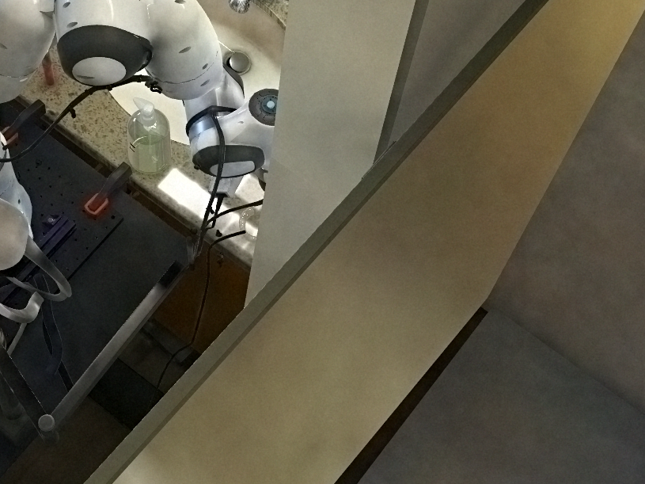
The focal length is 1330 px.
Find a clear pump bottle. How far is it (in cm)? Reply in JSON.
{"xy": [146, 120], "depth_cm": 224.0}
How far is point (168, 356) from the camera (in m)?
3.10
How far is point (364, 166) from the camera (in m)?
1.37
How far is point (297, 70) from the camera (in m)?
1.31
